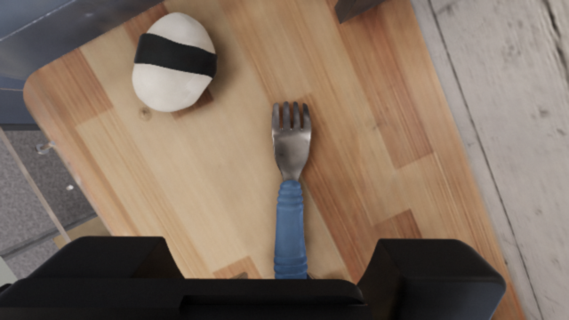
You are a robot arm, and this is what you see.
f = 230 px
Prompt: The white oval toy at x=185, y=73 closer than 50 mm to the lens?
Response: No.

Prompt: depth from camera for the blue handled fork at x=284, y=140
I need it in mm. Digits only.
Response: 143

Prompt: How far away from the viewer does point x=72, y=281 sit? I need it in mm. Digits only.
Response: 37

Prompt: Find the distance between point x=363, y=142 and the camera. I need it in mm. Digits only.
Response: 156

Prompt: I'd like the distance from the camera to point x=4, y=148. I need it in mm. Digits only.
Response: 738

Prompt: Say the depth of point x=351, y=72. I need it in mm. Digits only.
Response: 149

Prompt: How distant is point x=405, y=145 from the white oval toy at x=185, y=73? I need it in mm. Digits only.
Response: 145

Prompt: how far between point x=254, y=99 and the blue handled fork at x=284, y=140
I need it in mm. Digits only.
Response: 35

